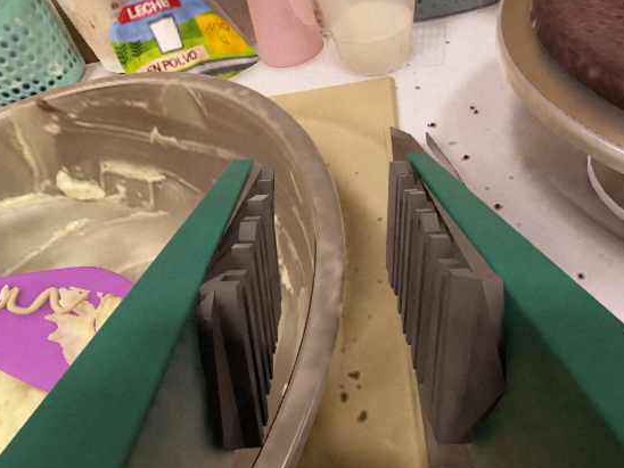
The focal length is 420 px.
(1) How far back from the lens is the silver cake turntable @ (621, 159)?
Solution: Roughly 16.8 cm
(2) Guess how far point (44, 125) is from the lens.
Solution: Roughly 31.0 cm
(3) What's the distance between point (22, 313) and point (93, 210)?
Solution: Roughly 9.6 cm
